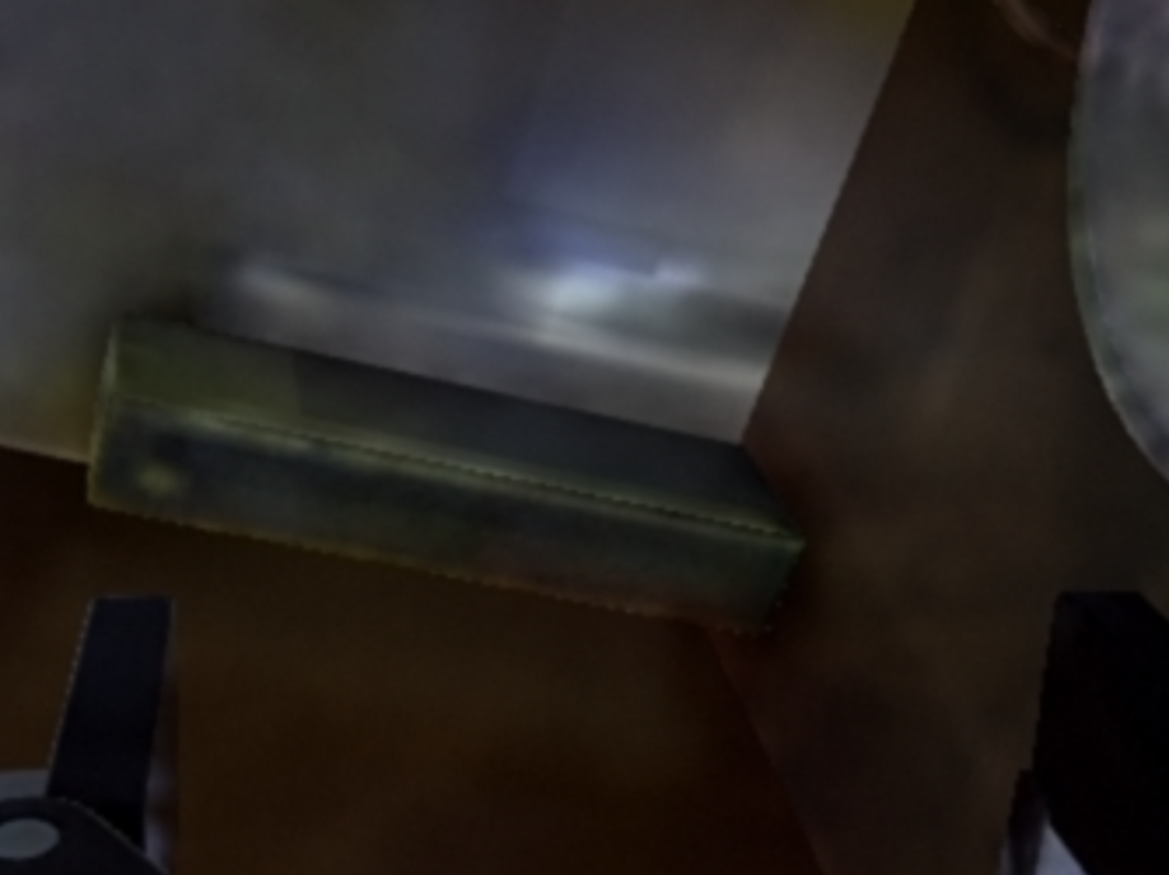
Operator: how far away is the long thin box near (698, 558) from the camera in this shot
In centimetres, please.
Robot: 32.6
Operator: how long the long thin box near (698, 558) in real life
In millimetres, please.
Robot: 126
